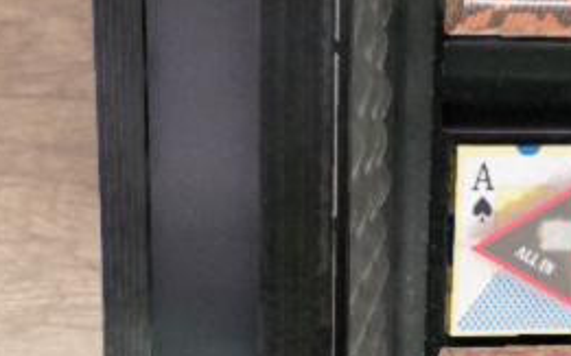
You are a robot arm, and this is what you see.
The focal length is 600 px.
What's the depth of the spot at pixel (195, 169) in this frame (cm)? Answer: 7.5 cm
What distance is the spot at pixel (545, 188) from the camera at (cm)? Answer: 27.9 cm
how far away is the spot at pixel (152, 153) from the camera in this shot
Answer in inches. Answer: 3.0 in
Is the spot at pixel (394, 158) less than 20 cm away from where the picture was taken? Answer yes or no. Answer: no
